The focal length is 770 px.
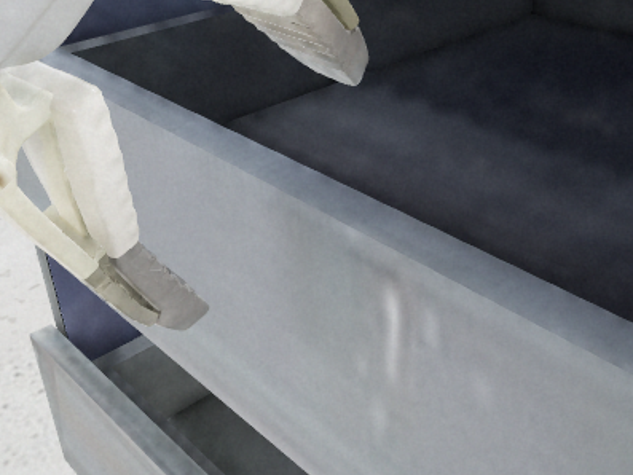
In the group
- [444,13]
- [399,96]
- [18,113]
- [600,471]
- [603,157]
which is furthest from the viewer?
[444,13]

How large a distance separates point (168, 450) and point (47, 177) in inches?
12.39

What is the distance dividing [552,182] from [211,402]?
344 mm

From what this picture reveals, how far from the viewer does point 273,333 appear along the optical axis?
296 millimetres

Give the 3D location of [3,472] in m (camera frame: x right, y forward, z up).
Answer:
(-0.448, 1.117, -0.337)

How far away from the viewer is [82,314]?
1.895 feet

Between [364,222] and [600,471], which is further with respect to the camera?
[364,222]

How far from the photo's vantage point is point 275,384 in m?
0.311

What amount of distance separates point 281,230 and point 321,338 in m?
0.041

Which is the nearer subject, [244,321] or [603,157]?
[244,321]

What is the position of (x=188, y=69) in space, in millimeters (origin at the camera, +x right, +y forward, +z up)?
(-87, 521, 114)

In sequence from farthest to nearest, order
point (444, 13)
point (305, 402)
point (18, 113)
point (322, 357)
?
point (444, 13), point (305, 402), point (322, 357), point (18, 113)

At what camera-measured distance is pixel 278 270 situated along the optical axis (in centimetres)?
27.5

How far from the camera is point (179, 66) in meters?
0.515

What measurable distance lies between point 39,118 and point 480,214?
30.7 centimetres

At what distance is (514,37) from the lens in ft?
2.317

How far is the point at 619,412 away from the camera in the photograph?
18.3cm

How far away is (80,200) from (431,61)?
51.8 centimetres

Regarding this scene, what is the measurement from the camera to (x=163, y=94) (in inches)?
20.28

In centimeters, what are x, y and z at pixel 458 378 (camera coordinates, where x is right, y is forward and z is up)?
(4.1, 22.3, -4.1)

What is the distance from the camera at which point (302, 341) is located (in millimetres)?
282

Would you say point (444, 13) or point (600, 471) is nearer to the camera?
point (600, 471)

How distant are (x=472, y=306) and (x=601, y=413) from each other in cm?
4.2
